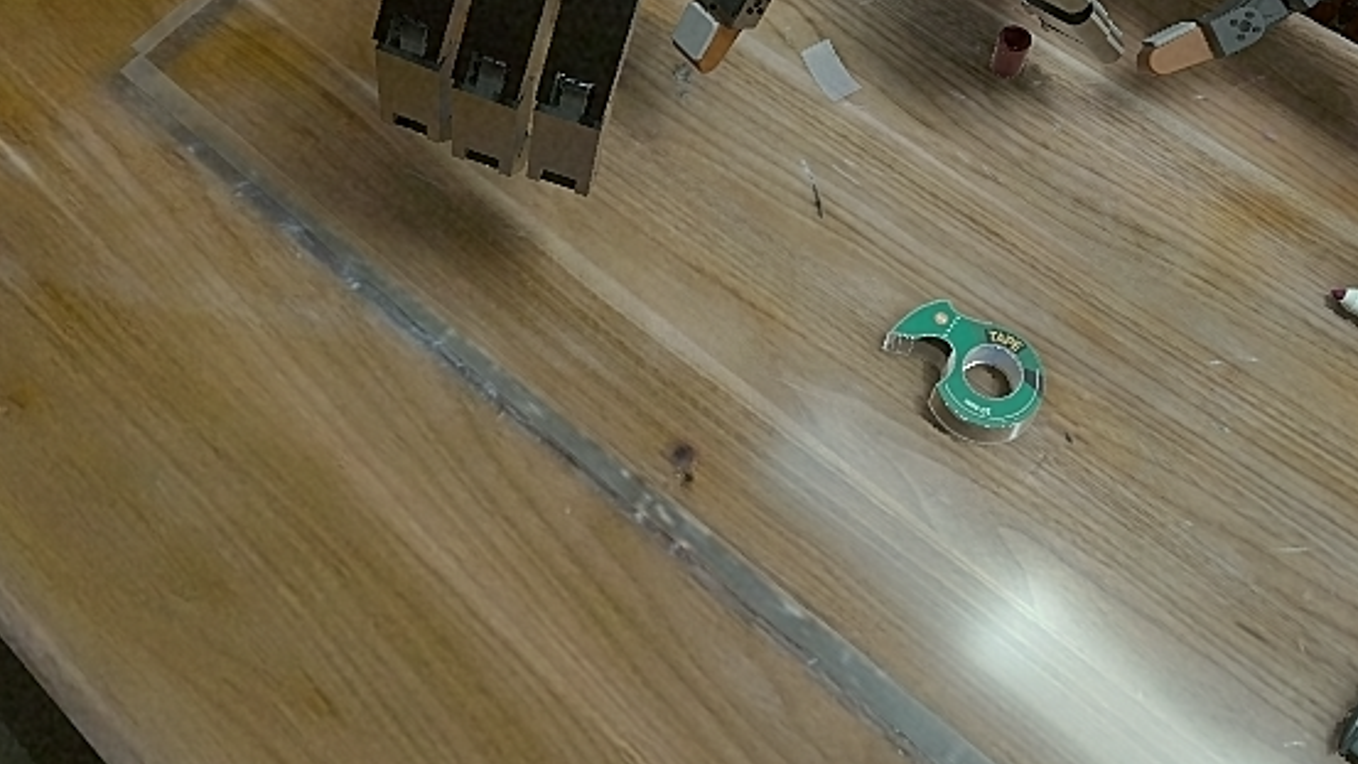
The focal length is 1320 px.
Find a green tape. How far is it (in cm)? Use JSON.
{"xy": [1025, 362], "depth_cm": 66.1}
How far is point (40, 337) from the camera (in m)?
0.743
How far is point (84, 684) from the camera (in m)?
0.650
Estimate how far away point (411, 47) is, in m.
0.583
